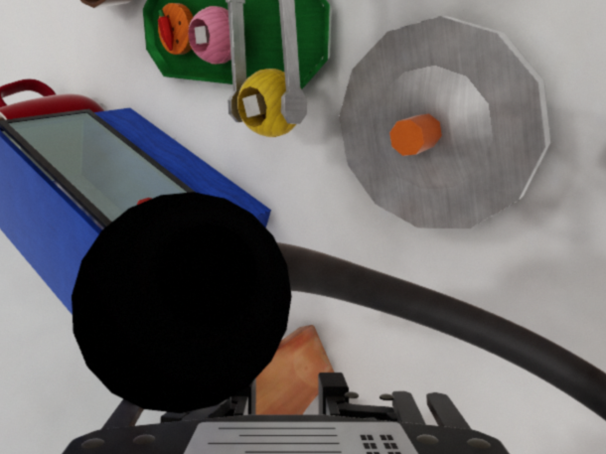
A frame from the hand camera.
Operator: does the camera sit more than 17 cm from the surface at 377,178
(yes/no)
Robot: Yes
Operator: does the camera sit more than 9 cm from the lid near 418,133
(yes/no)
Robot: Yes
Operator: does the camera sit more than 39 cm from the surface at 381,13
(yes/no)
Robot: No
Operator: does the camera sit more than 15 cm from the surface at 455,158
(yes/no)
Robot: Yes
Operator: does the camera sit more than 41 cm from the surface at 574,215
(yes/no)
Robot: No
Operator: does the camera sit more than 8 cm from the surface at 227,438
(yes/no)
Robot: Yes
